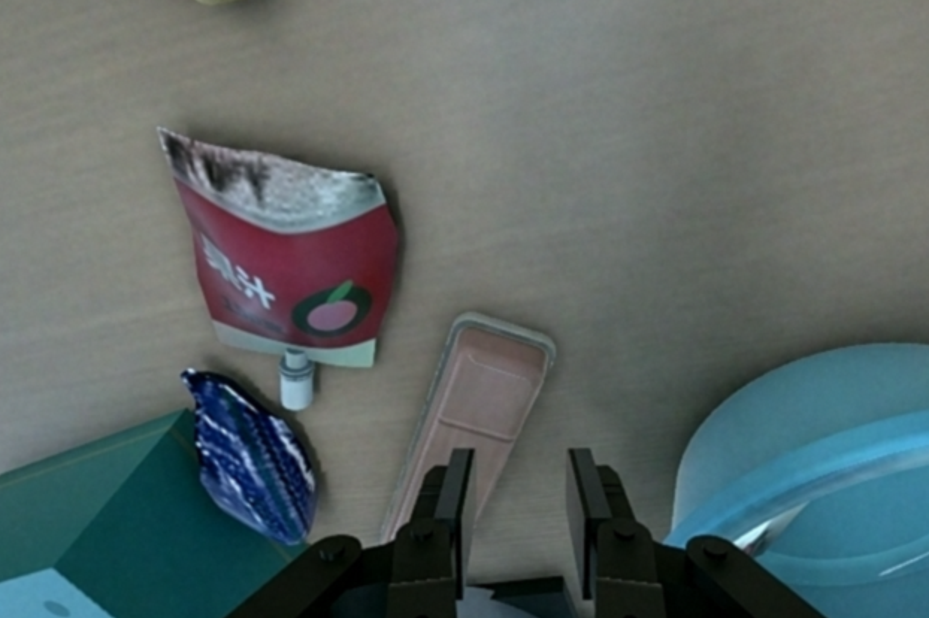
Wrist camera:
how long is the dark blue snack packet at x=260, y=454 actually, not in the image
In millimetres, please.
About 82mm.
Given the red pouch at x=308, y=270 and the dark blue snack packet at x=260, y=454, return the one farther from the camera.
The dark blue snack packet.
